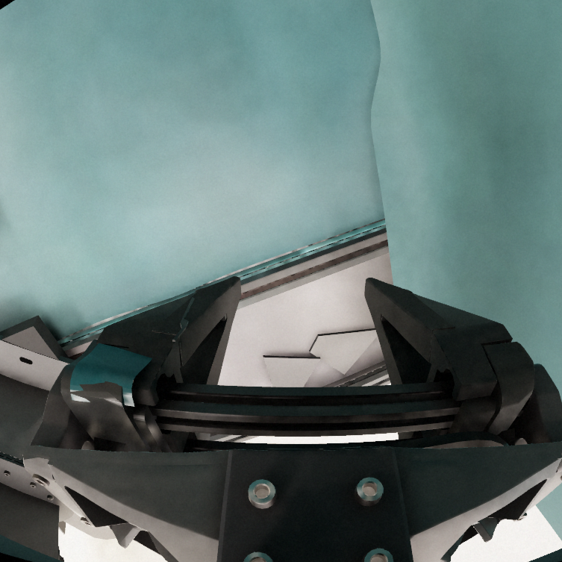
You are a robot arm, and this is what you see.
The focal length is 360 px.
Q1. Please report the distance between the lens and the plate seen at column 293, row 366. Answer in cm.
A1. 33.6

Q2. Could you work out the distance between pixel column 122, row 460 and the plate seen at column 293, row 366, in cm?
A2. 27.9

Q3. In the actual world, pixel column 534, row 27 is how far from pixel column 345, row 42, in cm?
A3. 13.0

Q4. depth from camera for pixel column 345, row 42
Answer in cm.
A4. 20.0

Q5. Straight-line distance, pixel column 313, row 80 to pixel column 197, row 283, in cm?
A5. 16.8

